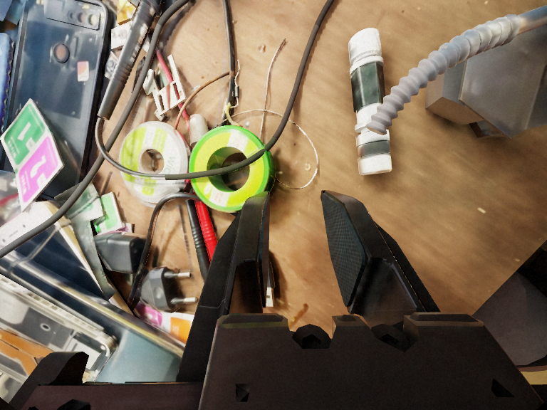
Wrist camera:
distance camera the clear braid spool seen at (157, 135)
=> about 13.9 cm
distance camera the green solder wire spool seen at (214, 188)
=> about 12.4 cm
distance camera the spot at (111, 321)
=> about 13.6 cm
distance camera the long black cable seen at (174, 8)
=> about 13.3 cm
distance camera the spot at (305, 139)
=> about 13.3 cm
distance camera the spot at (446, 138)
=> about 12.1 cm
